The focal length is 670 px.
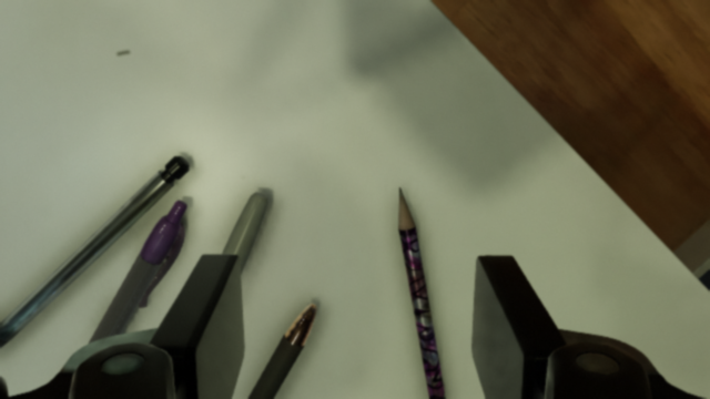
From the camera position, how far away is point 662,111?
3.376 ft

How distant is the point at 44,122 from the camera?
0.951 feet

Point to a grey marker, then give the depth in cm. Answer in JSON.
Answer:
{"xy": [251, 224], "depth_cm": 29.0}

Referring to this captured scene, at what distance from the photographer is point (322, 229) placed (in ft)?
0.99

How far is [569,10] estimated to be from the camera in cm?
99.1

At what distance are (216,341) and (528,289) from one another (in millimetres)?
51

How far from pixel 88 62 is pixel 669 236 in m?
1.01

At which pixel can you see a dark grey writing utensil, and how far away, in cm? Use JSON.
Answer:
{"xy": [293, 348], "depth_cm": 30.5}

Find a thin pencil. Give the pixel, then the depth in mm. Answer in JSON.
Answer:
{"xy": [424, 320], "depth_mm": 306}

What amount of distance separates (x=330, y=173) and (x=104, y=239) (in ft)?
0.34

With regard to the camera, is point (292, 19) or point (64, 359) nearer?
point (292, 19)

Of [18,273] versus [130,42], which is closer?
[130,42]

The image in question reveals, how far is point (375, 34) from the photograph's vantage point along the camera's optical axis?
283mm

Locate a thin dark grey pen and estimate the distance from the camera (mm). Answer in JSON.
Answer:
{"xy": [127, 220], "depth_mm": 291}

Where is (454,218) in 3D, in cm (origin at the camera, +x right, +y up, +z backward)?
(4.5, -0.9, -30.3)

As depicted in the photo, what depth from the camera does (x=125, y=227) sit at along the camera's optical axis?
29.4 centimetres

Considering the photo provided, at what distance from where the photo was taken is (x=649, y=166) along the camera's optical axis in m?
1.05

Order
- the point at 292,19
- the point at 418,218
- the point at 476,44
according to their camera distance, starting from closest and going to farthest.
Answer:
1. the point at 292,19
2. the point at 418,218
3. the point at 476,44

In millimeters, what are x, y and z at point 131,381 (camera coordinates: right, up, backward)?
(-26, -22, -79)

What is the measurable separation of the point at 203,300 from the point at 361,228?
20.0 centimetres

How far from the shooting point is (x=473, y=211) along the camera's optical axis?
0.991 ft
